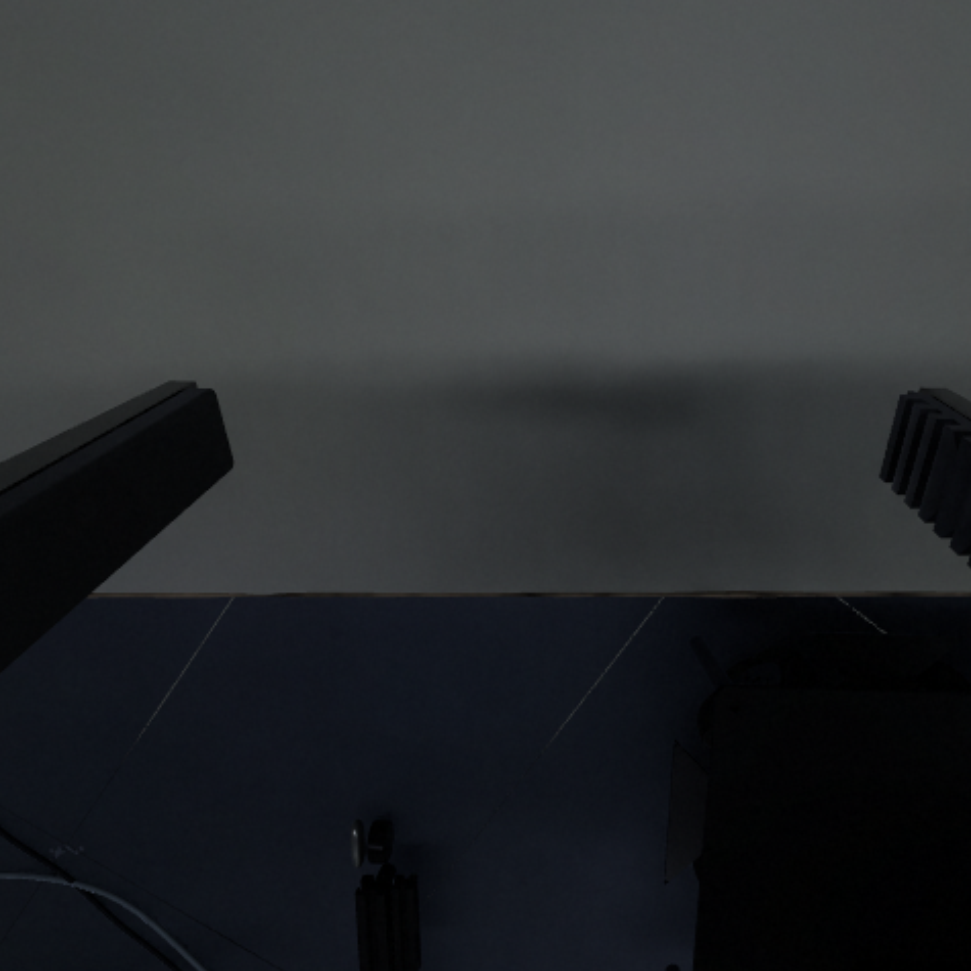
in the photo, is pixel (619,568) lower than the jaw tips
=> Yes.
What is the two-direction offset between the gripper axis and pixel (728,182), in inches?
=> Slide 1.5 inches to the right and 1.1 inches up.
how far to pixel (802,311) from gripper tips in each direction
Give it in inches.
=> To get to pixel (802,311): 2.2 inches to the right, 0.1 inches up and 2.9 inches forward.
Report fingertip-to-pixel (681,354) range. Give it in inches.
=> 3.0 inches from the fingertips.
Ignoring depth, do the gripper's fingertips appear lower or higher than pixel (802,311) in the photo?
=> In the photo, the gripper's fingertips appear lower than pixel (802,311).
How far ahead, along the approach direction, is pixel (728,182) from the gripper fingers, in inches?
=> I'd say 3.3 inches.
